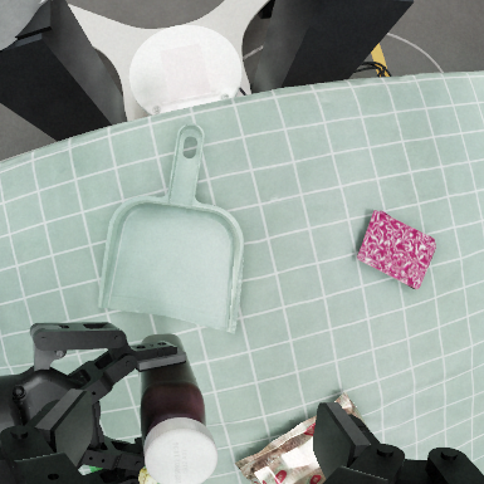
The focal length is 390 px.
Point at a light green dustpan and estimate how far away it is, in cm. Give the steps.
Location: (159, 277)
Edge pixels: (166, 316), (194, 123)
Span in pixels = √((194 - 166)² + (316 - 123)²) = 195 px
Physical span ≈ 20.5 cm
Depth = focal length · physical span / span in pixels = 390 · 20.5 / 195 = 41.0 cm
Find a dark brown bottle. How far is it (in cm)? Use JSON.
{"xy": [180, 385], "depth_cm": 23.0}
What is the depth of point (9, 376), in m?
0.216
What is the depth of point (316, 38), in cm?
52.3
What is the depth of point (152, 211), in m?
0.412
